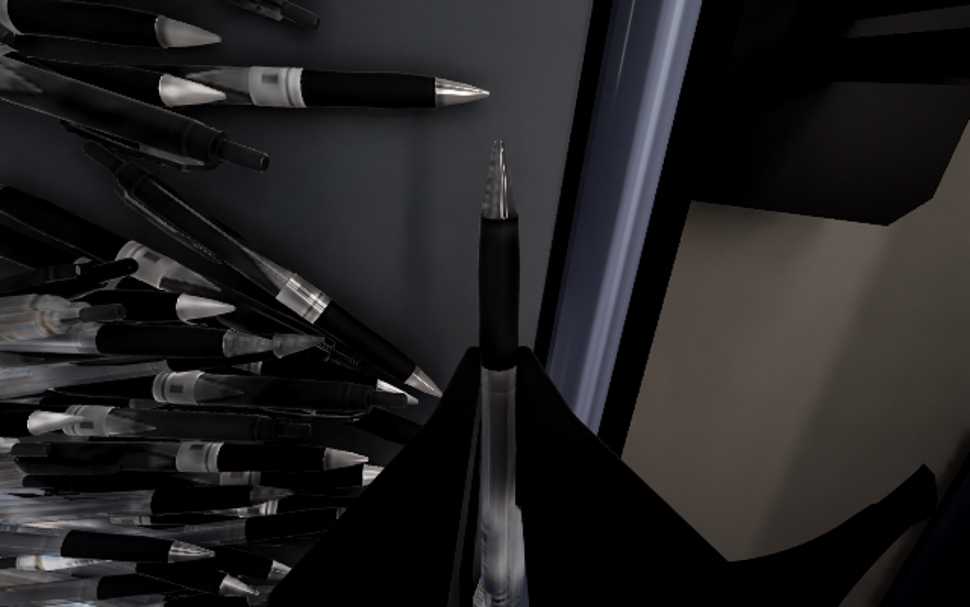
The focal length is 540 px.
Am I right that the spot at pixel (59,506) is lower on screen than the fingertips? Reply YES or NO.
YES.
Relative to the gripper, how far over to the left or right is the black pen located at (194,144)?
Left: 2.9 inches.
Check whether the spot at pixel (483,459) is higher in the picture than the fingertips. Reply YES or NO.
NO.
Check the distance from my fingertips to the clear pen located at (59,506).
7.1 inches.
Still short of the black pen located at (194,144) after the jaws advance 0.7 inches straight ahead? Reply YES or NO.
YES.
